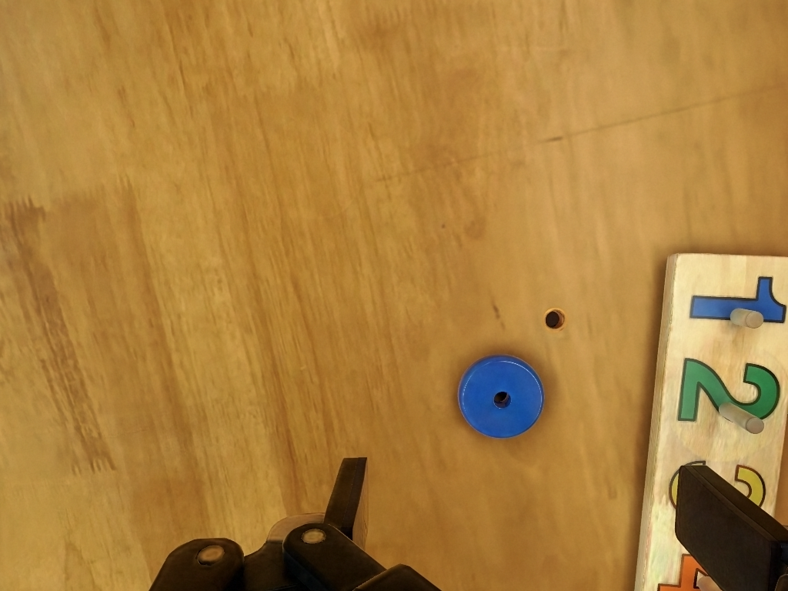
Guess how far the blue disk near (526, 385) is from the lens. 23.8cm.
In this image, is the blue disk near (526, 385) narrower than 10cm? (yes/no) Yes
